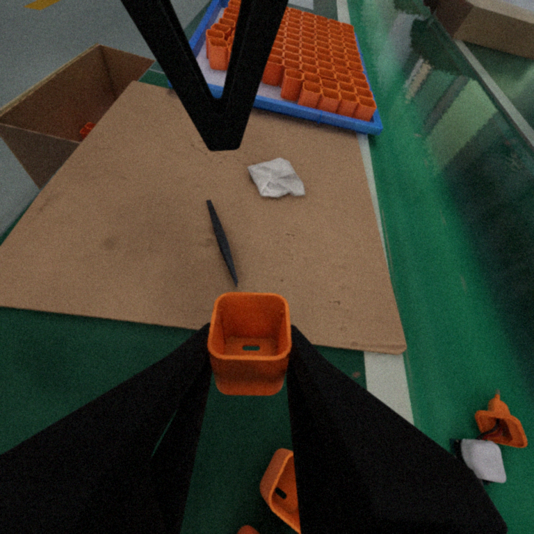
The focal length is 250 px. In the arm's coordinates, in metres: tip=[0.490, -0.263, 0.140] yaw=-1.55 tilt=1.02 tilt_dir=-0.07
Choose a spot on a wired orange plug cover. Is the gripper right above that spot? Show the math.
Wired orange plug cover: pixel (487, 422)
Spot straight below the gripper: (232, 375)
Error right in the picture: about 0.224 m
Error up in the picture: about -0.030 m
Picture right, in the arm's axes = (cos(yaw), sin(yaw)) = (cos(-1.55), sin(-1.55)) = (0.021, -1.000)
Picture up, in the arm's axes = (-sin(yaw), cos(yaw)) = (1.000, 0.021)
Move = error right * picture right + error up * picture up = 0.224 * (0.021, -1.000) + (-0.030) * (1.000, 0.021) = (-0.025, -0.225) m
Goal = tip + move = (0.490, -0.263) + (-0.025, -0.225) = (0.465, -0.488) m
Distance to move = sqrt((-0.025)^2 + (-0.225)^2) = 0.226 m
Lined up (within 0.02 m)? 0.226 >= 0.02, so no
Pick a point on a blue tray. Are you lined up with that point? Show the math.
Blue tray: pixel (262, 101)
Spot straight below the gripper: (232, 375)
Error right in the picture: about 0.013 m
Error up in the picture: about 0.403 m
Picture right, in the arm's axes = (cos(yaw), sin(yaw)) = (cos(-1.55), sin(-1.55)) = (0.021, -1.000)
Picture up, in the arm's axes = (-sin(yaw), cos(yaw)) = (1.000, 0.021)
Move = error right * picture right + error up * picture up = 0.013 * (0.021, -1.000) + 0.403 * (1.000, 0.021) = (0.403, -0.005) m
Goal = tip + move = (0.490, -0.263) + (0.403, -0.005) = (0.893, -0.268) m
Distance to move = sqrt(0.403^2 + (-0.005)^2) = 0.403 m
Lined up (within 0.02 m)? 0.403 >= 0.02, so no
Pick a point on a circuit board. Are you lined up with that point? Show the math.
Circuit board: pixel (492, 463)
Spot straight below the gripper: (232, 375)
Error right in the picture: about 0.204 m
Error up in the picture: about -0.057 m
Picture right, in the arm's axes = (cos(yaw), sin(yaw)) = (cos(-1.55), sin(-1.55)) = (0.021, -1.000)
Picture up, in the arm's axes = (-sin(yaw), cos(yaw)) = (1.000, 0.021)
Move = error right * picture right + error up * picture up = 0.204 * (0.021, -1.000) + (-0.057) * (1.000, 0.021) = (-0.053, -0.205) m
Goal = tip + move = (0.490, -0.263) + (-0.053, -0.205) = (0.437, -0.468) m
Distance to move = sqrt((-0.053)^2 + (-0.205)^2) = 0.212 m
Lined up (within 0.02 m)? 0.212 >= 0.02, so no
